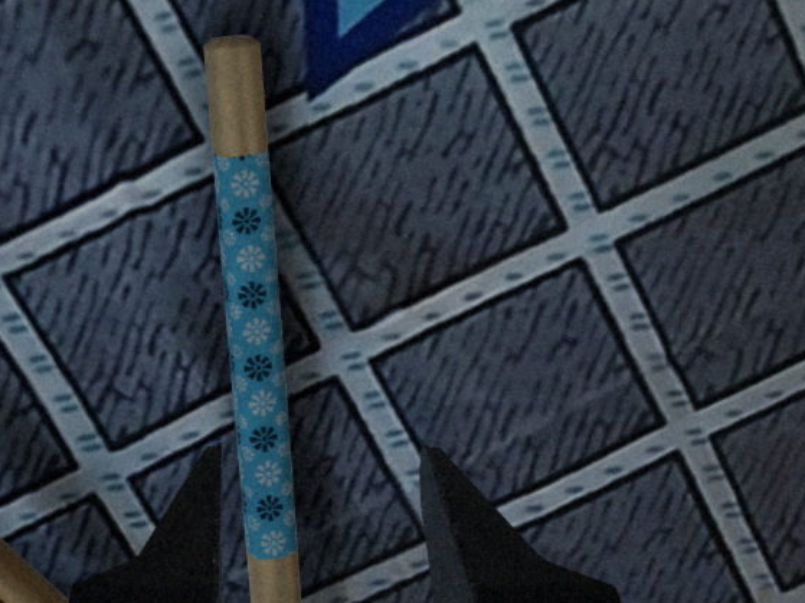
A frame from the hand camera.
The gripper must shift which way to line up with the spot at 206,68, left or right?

left

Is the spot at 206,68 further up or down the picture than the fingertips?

up

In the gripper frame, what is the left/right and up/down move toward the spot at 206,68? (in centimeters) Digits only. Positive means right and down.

(-1.4, -2.0)

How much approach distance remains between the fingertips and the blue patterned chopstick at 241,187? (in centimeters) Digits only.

7.0

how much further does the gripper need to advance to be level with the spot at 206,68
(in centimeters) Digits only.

7.6

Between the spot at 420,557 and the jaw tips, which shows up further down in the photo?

the spot at 420,557

